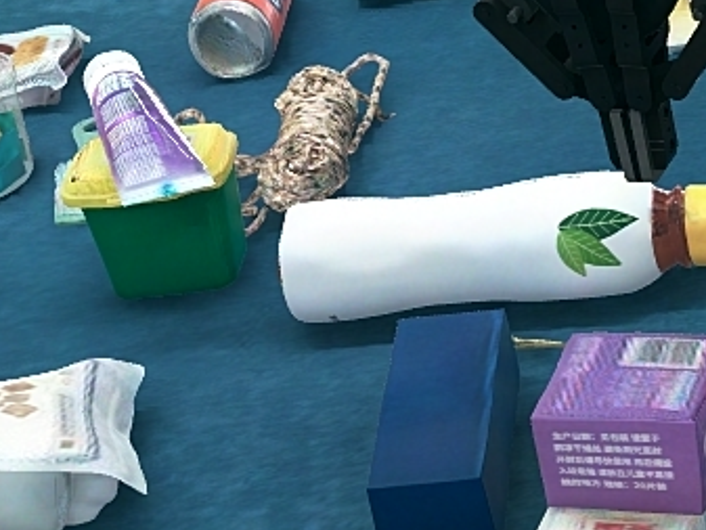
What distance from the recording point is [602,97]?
119.2 centimetres

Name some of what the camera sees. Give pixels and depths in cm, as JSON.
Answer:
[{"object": "purple toothpaste tube", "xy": [126, 95], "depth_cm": 145.4}, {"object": "dark blue box", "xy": [461, 424], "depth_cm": 118.1}, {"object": "white bottle", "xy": [541, 241], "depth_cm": 132.2}, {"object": "yellow lidded green box", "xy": [214, 248], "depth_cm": 144.1}, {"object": "beige braided rope", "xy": [323, 118], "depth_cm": 156.3}]

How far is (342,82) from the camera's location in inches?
63.60

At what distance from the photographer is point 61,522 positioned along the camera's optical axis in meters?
1.235

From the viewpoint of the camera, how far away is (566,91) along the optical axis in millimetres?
1199

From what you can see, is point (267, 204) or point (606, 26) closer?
point (606, 26)

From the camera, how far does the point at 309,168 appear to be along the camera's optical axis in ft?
4.936

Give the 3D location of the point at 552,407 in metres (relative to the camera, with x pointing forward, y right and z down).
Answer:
(1.076, 0.079, 0.056)

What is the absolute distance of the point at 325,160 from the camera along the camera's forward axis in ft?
4.980

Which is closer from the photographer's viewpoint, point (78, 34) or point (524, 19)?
point (524, 19)

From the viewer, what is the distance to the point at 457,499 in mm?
1141

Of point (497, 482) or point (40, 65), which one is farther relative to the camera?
point (40, 65)

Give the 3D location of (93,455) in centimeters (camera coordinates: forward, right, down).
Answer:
(121.7, -11.7, 8.6)

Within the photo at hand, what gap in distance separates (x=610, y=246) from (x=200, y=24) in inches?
19.60

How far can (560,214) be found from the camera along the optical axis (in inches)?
52.02

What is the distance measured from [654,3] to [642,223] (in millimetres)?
185

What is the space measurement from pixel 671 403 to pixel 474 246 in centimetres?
28.5

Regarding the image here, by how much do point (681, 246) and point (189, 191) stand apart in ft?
0.876
